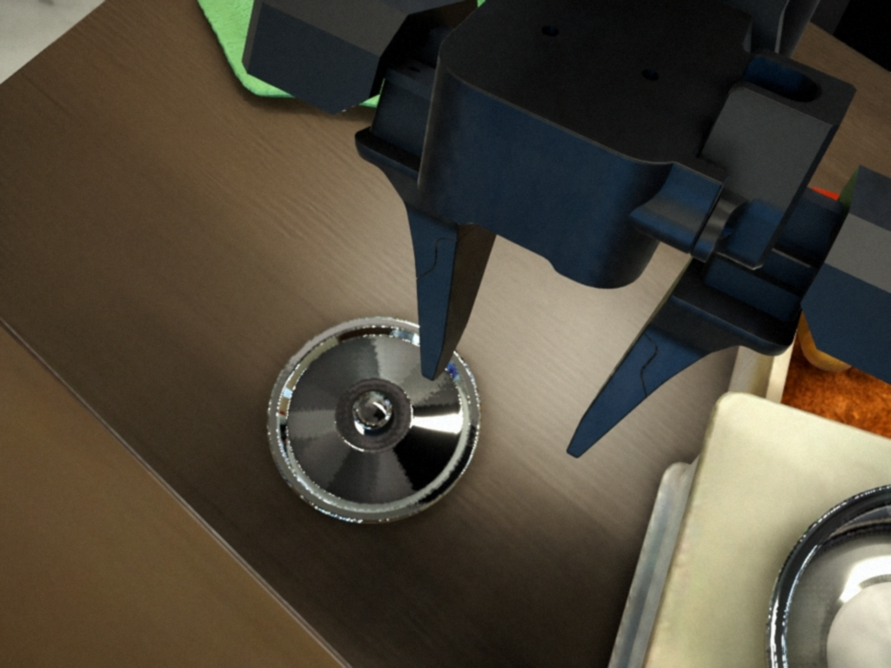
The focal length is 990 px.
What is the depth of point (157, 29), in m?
0.542
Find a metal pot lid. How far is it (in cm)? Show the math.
Pixel: (336, 455)
Edge pixels: (287, 362), (459, 480)
Size in pixels = sqrt((459 - 287)^2 + (480 - 362)^2) = 209 px
Physical size ≈ 9.8 cm
Depth = focal length * physical size / size in pixels = 990 * 9.8 / 209 = 46.4 cm
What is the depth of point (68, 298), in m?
0.484
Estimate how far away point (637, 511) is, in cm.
43.7
